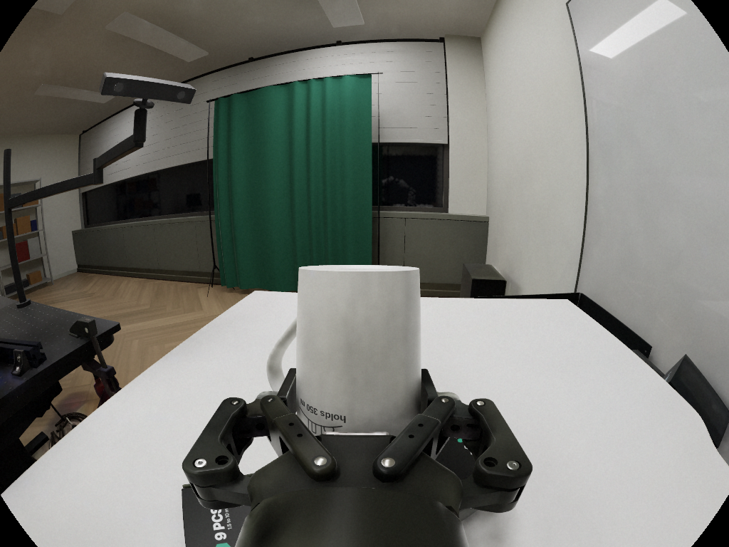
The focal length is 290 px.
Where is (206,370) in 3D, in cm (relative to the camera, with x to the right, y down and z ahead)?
(-23.0, 14.0, 36.8)

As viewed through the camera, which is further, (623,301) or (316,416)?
(623,301)

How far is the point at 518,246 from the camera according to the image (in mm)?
1732

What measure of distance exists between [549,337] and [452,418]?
0.419m

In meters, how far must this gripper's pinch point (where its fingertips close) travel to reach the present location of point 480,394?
0.207

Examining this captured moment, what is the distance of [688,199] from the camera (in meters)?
0.380

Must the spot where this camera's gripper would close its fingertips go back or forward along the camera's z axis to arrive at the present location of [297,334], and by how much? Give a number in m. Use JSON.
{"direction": "back", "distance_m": 0.037}

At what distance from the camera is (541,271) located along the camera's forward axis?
136.9cm

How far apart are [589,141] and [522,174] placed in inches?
31.66

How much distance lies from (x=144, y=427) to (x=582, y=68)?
158.4 cm

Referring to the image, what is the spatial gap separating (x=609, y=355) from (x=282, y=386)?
50.2cm

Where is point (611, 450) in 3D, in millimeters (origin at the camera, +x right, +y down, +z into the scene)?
(257, 184, 188)

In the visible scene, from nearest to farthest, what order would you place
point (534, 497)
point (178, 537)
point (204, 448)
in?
point (204, 448) → point (178, 537) → point (534, 497)

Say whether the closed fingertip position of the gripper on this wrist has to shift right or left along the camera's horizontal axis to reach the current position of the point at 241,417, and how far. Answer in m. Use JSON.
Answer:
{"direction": "left", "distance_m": 0.060}

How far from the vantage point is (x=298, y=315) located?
15.9cm

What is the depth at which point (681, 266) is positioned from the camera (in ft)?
1.384

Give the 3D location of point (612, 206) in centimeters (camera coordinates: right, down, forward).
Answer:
(84.7, -23.0, 73.3)

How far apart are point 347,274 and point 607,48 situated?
1221 mm

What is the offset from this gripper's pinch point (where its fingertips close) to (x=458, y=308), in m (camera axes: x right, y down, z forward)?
(0.203, 0.002, 0.399)

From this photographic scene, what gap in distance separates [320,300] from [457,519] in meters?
0.111

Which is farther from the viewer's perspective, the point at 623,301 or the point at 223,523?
the point at 623,301

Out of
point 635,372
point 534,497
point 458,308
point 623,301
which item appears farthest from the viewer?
point 623,301

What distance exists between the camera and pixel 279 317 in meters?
0.559

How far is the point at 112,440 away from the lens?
20.3 centimetres

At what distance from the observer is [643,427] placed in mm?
198

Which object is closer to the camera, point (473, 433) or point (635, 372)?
point (473, 433)

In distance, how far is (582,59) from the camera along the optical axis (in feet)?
2.348
